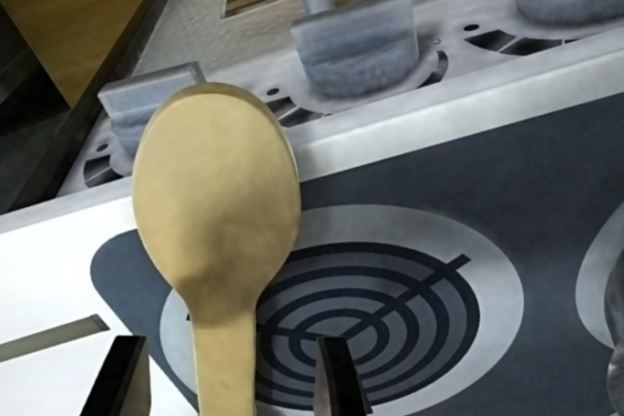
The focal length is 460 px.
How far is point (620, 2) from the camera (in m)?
0.130
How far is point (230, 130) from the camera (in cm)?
9.9
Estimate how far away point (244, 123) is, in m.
0.098
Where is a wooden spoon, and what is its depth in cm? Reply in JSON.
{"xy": [199, 181], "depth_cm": 10.4}
